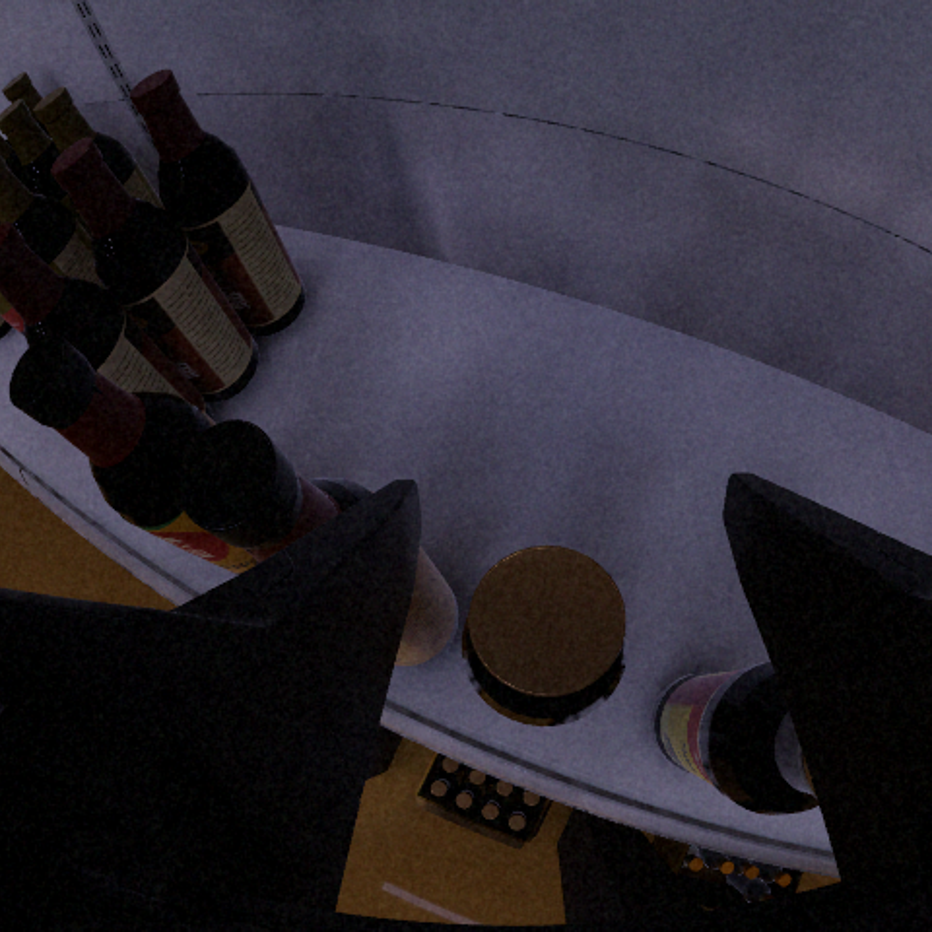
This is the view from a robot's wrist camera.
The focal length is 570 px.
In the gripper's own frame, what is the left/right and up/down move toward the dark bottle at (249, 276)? 21.9 centimetres to the left and 1.0 centimetres up
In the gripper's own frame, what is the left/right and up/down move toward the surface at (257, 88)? 21.6 centimetres to the left and 16.4 centimetres up
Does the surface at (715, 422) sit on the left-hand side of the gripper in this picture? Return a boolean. false
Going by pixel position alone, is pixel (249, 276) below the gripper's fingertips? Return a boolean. false
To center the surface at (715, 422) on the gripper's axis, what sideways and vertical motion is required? 13.6 centimetres to the right and 9.8 centimetres down
